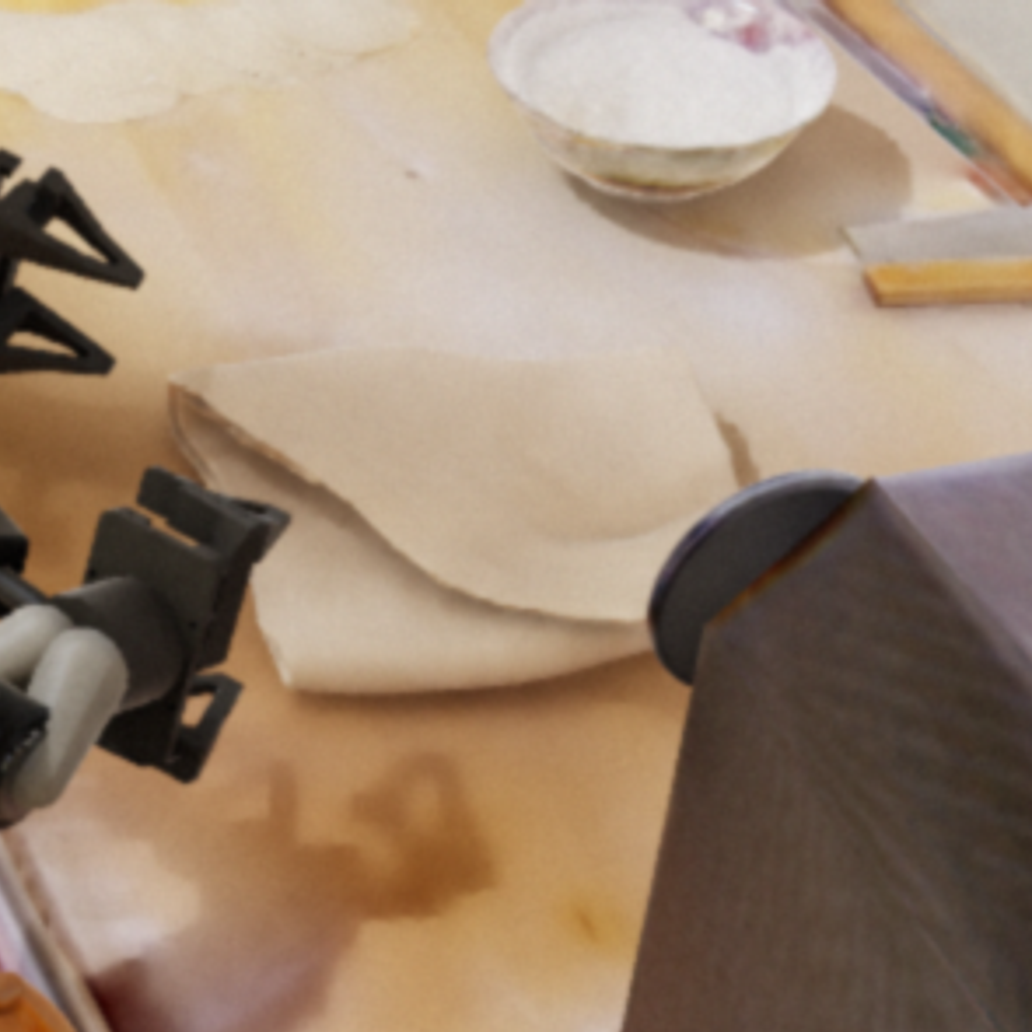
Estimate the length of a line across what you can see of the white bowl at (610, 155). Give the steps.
Physical size ≈ 20.2 cm
Opposite edges: (511, 101), (832, 101)
Size in the image = 832 - 511 = 321 px
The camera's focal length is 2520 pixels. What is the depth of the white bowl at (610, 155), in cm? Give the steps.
Distance = focal length * physical size / size in the image = 2520 * 20.2 / 321 = 158.6 cm
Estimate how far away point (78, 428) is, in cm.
144.7
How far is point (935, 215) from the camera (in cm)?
163.3
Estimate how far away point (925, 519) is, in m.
0.73
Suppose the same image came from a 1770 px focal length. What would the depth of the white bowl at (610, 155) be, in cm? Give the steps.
Distance = focal length * physical size / size in the image = 1770 * 20.2 / 321 = 111.4 cm
